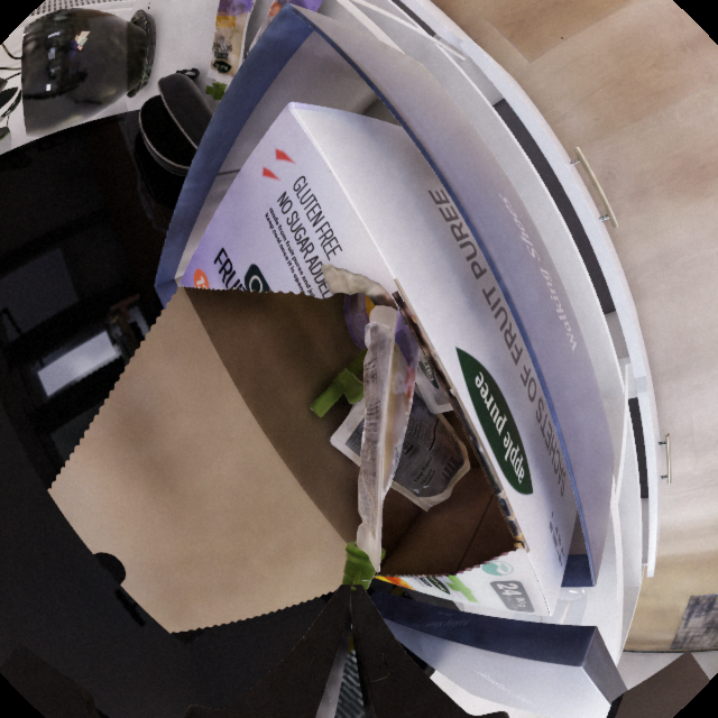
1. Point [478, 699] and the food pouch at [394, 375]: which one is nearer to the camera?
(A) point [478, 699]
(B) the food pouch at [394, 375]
B
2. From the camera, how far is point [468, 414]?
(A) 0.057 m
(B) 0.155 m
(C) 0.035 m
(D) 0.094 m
D
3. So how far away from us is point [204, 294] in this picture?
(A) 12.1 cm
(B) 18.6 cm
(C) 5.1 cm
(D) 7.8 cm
B
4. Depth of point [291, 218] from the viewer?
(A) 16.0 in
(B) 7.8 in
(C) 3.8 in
C
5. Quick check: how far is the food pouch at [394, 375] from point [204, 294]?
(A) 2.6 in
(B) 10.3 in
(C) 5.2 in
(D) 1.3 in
C
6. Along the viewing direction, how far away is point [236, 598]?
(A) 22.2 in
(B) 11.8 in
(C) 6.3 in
C
